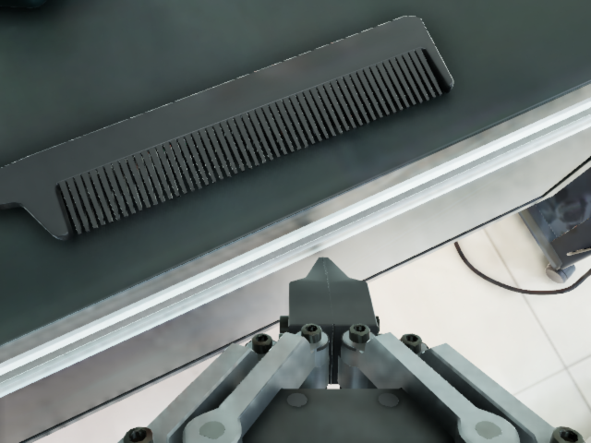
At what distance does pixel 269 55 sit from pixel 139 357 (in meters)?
0.15

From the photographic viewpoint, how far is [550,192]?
0.36m

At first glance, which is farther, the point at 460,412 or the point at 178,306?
the point at 178,306

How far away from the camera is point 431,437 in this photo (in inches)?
4.42

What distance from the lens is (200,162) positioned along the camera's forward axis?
0.15m

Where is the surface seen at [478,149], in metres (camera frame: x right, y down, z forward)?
(0.059, -0.023, 0.180)

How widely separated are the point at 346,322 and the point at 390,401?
0.115 ft

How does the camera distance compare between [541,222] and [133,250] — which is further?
[541,222]

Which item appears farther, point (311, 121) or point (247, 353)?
point (311, 121)

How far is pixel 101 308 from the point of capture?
149 millimetres

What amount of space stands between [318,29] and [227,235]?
69 millimetres

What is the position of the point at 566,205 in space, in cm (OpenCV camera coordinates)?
(57.5, -3.4, 118.7)

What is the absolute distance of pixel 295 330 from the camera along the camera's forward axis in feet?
0.51

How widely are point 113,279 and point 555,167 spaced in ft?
0.75

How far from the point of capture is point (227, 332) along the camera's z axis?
0.29 metres

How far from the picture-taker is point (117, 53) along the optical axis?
0.17 m

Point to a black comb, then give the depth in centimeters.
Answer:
(381, 54), 16.1 centimeters

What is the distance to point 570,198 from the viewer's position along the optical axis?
3.908 feet
